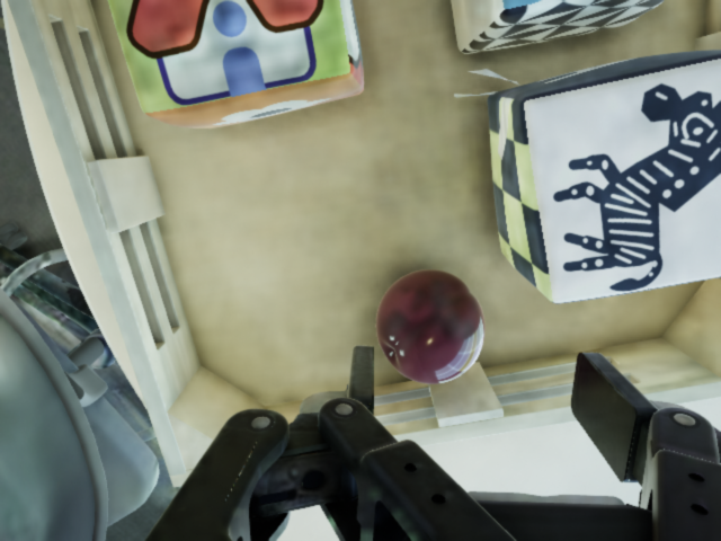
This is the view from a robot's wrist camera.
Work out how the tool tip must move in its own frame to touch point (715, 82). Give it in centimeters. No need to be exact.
Move the gripper 8 cm to the right, 9 cm up and 2 cm forward.
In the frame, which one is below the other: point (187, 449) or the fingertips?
In the frame, point (187, 449) is below the fingertips.
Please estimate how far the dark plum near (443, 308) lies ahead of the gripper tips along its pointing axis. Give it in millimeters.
Looks like 58 mm.
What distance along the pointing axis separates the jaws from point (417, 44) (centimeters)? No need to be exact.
10 cm more.
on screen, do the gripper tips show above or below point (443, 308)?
The gripper tips appear below point (443, 308) in the image.
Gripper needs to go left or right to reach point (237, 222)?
Going by the photo, left.
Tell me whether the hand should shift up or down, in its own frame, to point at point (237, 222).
Shift up.
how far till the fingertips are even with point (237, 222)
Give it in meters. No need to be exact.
0.10 m along the approach axis.
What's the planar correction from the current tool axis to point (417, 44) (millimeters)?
Aligning the claw with point (417, 44) in the end effector's frame takes 12 mm to the left and 118 mm up.
